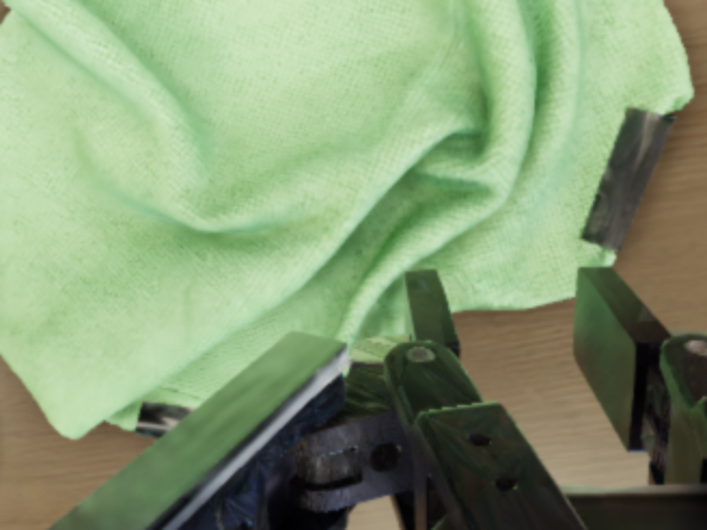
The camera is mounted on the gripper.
<question>Find the distance between pixel (529,85) and the camera.</question>
<answer>24.0cm or so.</answer>
<question>For this image, determine the depth of pixel (533,225).</question>
<answer>Looks like 27.3cm.</answer>
<question>Pixel (52,3) — depth?</question>
<answer>That's 23.3cm.</answer>
<question>Which is farther out, pixel (608,468) or pixel (673,496)?</question>
<answer>Pixel (608,468) is further.</answer>
<question>Is pixel (251,177) out past 14cm from the camera?</question>
<answer>yes</answer>
<question>how far is pixel (251,177) from pixel (52,3) in real life</question>
<answer>Approximately 8.2cm.</answer>
<question>How far back from the lens is pixel (451,459)?</question>
<answer>Around 9.3cm.</answer>
